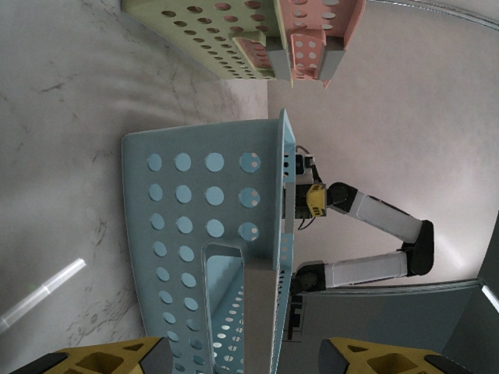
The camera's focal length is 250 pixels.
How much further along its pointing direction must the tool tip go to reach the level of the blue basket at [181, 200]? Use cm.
12.1 cm along the approach axis.
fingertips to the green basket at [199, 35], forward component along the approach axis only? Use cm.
Around 9.9 cm forward.
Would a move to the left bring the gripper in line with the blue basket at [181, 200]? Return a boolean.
True
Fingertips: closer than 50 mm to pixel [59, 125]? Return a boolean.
False
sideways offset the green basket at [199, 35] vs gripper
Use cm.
3.2 cm to the left, roughly.
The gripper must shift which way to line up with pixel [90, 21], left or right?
Left.
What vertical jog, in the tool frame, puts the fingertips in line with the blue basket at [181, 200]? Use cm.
The gripper should go 2.2 cm up.
